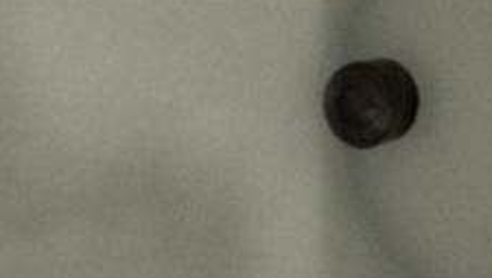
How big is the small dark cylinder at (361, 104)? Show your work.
Physical size ≈ 1.8 cm
Edges: (324, 114), (417, 91)
Apparent size = √((417 - 324)² + (114 - 91)²) = 96 px
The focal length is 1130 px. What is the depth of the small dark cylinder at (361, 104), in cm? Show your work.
Distance = focal length · physical size / apparent size = 1130 · 1.8 / 96 = 21.2 cm
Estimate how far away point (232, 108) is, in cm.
21.0
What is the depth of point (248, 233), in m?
0.21
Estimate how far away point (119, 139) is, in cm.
19.3
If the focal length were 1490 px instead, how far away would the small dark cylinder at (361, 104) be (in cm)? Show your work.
Distance = focal length · physical size / apparent size = 1490 · 1.8 / 96 = 27.9 cm
